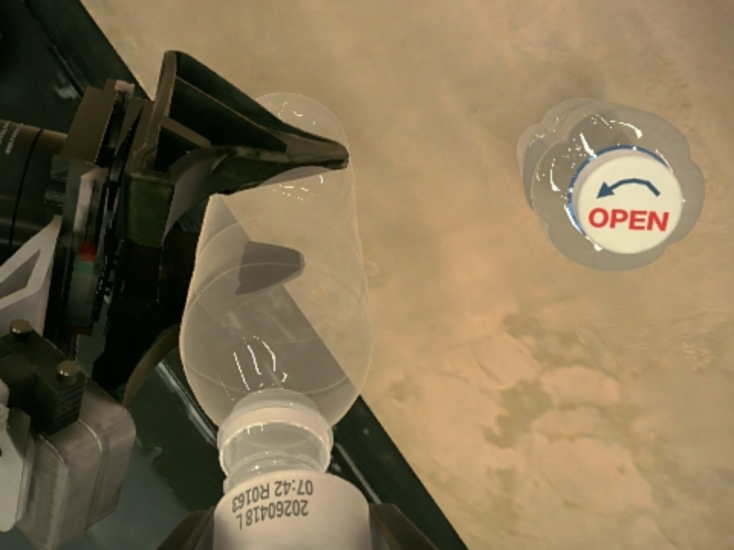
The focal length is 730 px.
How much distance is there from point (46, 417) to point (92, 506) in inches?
1.38

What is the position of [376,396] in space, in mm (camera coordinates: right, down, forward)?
(6, 74, 448)

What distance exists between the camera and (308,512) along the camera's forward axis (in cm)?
12.6

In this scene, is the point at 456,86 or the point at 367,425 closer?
the point at 456,86

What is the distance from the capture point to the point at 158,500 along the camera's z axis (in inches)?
19.40

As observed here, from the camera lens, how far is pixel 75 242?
0.212 meters

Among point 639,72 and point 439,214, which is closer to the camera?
point 639,72

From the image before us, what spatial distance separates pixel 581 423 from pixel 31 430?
1.080ft

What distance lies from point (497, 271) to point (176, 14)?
0.766 ft

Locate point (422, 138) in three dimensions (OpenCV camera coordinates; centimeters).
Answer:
(3.1, -7.5, 40.5)

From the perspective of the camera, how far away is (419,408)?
1.458ft

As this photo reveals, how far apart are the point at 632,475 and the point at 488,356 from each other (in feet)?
0.354

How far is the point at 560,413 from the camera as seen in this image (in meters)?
0.429

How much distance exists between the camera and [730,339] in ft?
1.317

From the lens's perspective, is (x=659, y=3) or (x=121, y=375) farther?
(x=659, y=3)

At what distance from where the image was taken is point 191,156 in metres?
0.217

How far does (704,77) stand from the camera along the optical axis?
14.68 inches

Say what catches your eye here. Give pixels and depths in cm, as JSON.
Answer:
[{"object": "clear bottle", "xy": [286, 255], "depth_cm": 22.9}]
